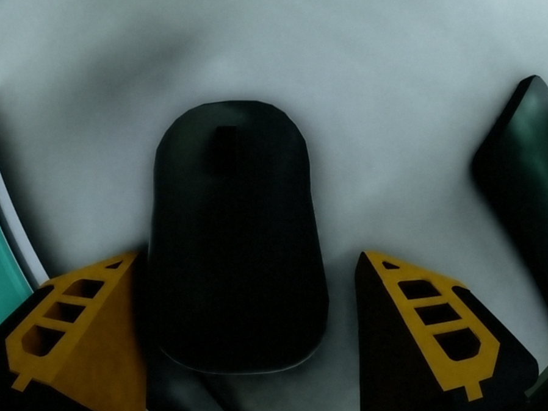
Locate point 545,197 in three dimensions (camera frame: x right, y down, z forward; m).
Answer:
(0.134, -0.003, 0.106)

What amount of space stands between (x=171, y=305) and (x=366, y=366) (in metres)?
0.063

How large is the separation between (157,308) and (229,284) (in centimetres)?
2.4

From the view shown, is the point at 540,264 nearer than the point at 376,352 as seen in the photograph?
No

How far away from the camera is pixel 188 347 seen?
7.7 centimetres

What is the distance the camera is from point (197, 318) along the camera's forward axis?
75 millimetres

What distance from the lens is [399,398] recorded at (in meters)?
0.058

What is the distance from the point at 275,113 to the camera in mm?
95

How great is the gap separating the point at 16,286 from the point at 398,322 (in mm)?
125

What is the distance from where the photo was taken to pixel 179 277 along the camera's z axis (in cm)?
7.7

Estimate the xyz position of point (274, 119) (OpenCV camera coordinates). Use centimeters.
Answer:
(0.0, -2.7, 9.3)

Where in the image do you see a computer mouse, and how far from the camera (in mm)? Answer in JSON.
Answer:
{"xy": [218, 255], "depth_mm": 77}

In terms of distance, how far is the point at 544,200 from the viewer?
10.6 cm

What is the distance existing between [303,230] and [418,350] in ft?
0.148

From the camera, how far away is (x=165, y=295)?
0.077m

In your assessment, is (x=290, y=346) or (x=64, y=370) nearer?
(x=64, y=370)

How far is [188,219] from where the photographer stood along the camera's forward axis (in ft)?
0.262

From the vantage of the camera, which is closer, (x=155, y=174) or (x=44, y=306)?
(x=44, y=306)
